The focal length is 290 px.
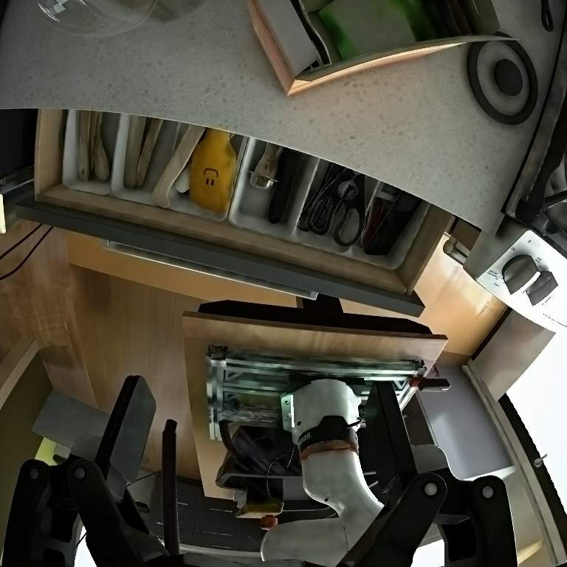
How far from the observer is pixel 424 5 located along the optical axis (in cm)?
11.0

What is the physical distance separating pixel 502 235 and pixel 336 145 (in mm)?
243

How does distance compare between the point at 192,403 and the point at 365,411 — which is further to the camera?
the point at 192,403

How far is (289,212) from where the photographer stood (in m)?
0.438

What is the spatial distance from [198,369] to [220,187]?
1.453ft

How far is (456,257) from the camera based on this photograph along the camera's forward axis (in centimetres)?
46.0

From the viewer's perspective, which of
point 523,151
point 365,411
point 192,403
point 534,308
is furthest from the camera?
point 192,403

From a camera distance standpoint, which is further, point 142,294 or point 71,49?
point 142,294

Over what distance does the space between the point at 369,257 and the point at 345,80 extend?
29.1cm

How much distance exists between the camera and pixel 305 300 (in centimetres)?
70.1

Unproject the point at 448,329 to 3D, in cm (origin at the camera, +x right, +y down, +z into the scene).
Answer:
(103.8, 29.0, 160.3)

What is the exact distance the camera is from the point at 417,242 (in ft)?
1.376

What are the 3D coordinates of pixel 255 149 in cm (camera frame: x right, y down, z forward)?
(-4.1, -19.2, 38.4)

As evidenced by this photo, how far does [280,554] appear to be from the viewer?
0.291 metres

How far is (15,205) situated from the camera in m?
0.297

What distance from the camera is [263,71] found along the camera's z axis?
8.19 inches

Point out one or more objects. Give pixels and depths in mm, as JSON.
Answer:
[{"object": "pale wooden utensil", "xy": [184, 145], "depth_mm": 337}, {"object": "black utensil", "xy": [396, 218], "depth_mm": 417}, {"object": "yellow spatula", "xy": [209, 156], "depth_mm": 345}]

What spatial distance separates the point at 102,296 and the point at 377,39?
5.472 feet
